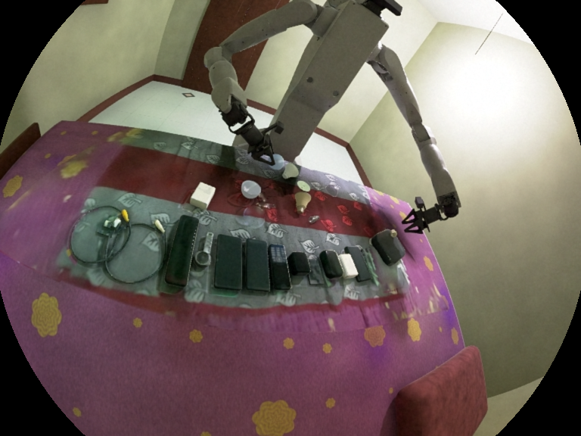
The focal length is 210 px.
Is it more than 300 mm from the camera to the long black case @ (181, 244)?
[1] No
[2] Yes
2

Is the camera more than 700 mm away from the black rectangular slab @ (227, 274)?
[1] No
[2] Yes
1

What's the z-distance of the black glossy case @ (336, 272) from the camera?
[1] 539 mm
[2] 311 mm
[3] 936 mm
1

Say whether the spot at (439, 239) is located less than 900 mm from the camera that shot this.
[1] No
[2] Yes
1

Nearer to camera: the keypad phone @ (280, 260), or the spot at (247, 31)?
[1] the spot at (247, 31)
[2] the keypad phone @ (280, 260)
2

Give the range difference of the spot at (440, 173) relative to the spot at (368, 307).
[1] 23 mm
[2] 74 mm
[3] 42 mm
[4] 133 mm
4

What's the depth of the spot at (349, 383) in this frame?
[1] 1307 mm
[2] 369 mm
[3] 196 mm
[4] 695 mm
2

For this image, determine the depth of the spot at (406, 328).
[1] 784 mm
[2] 551 mm
2

